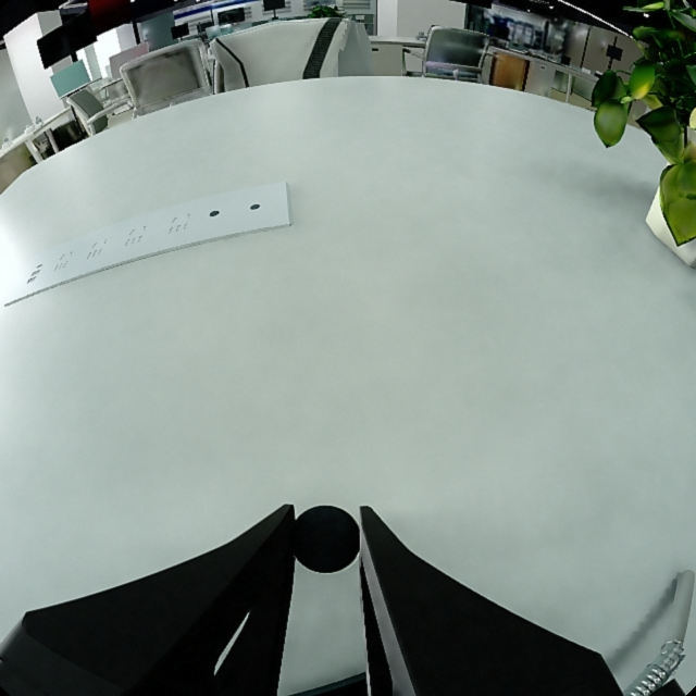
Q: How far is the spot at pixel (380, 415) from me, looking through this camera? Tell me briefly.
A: Roughly 14.3 centimetres from the viewpoint.
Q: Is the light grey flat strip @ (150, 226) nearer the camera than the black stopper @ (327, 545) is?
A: No
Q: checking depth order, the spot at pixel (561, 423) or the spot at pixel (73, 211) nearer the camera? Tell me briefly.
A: the spot at pixel (561, 423)
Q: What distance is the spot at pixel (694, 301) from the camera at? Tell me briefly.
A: 18.6 centimetres.
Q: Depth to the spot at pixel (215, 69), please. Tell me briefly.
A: About 58.2 centimetres.
